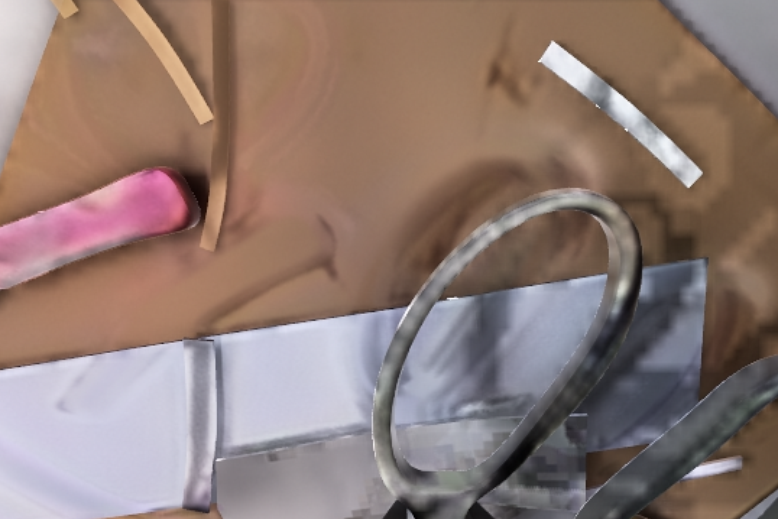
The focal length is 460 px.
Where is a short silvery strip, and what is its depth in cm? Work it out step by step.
Pixel: (664, 151)
Edge pixels: (546, 49), (697, 179)
Apparent size = sqrt((697 - 546)^2 + (179 - 49)^2) = 199 px
True size ≈ 5.8 cm
Depth = focal length * true size / apparent size = 460 * 5.8 / 199 = 13.4 cm
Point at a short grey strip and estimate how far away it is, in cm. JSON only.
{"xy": [204, 372], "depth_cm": 15.5}
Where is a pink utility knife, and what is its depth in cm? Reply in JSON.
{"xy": [146, 208], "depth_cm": 13.1}
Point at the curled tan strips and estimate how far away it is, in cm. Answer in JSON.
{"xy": [143, 22], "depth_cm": 11.8}
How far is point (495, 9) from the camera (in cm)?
12.1
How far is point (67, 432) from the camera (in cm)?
16.7
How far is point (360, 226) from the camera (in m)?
0.142
